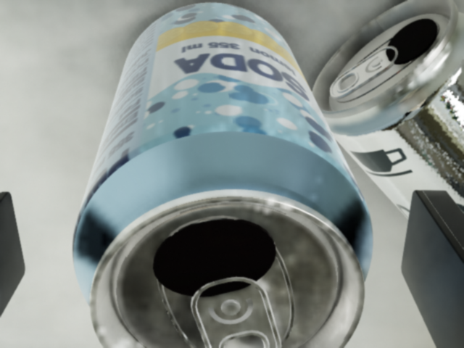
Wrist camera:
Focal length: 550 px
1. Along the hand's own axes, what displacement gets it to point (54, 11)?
Left 2.3 inches, up 1.3 inches, forward 3.4 inches.
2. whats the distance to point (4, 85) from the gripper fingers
4.7 inches.
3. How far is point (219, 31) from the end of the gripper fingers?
2.2 inches.
